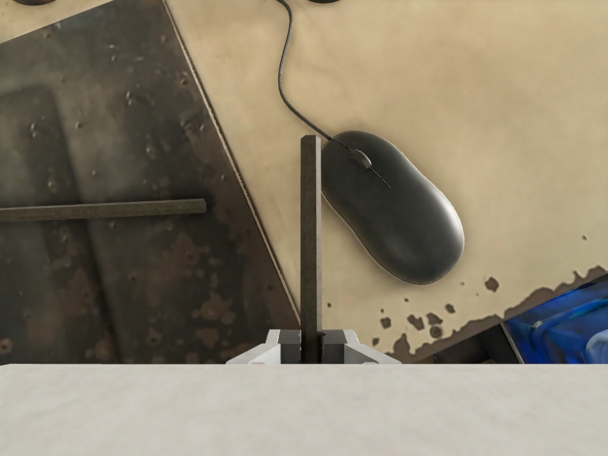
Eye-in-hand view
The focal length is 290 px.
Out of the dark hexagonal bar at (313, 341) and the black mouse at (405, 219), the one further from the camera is the black mouse.
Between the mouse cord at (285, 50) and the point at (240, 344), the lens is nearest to the point at (240, 344).
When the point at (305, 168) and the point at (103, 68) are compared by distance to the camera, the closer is the point at (305, 168).
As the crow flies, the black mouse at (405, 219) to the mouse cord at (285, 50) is 0.163 meters.
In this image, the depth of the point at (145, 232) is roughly 0.204 meters.
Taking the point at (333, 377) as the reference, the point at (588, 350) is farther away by 0.144 meters.
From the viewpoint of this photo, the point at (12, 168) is 0.212 meters away.
